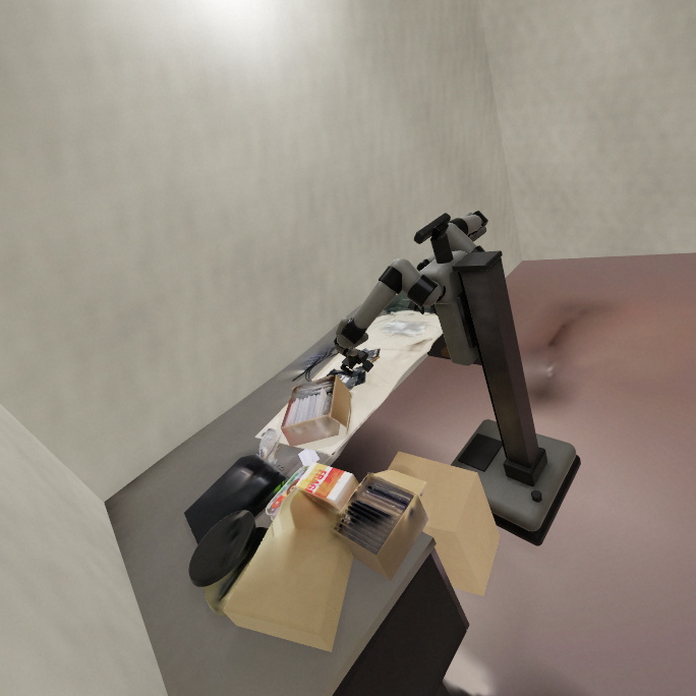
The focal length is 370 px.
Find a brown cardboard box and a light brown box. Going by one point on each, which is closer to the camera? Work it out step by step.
Brown cardboard box: pixel (382, 509), depth: about 99.2 cm
Light brown box: pixel (285, 586), depth: about 89.2 cm
Depths: 89.2 < 99.2
Closer to the camera: light brown box
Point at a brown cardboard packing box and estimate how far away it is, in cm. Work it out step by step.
Location: (313, 429)
Opposite edges: (283, 418), (349, 401)
Apparent span = sqrt((349 - 283)^2 + (418 - 401)^2) = 68 px
Actual span: about 28.5 cm
Depth = focal length * actual span / apparent span = 370 * 28.5 / 68 = 155.1 cm
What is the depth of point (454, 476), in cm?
146.3
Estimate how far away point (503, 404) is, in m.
1.444
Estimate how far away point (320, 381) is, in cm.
167.1
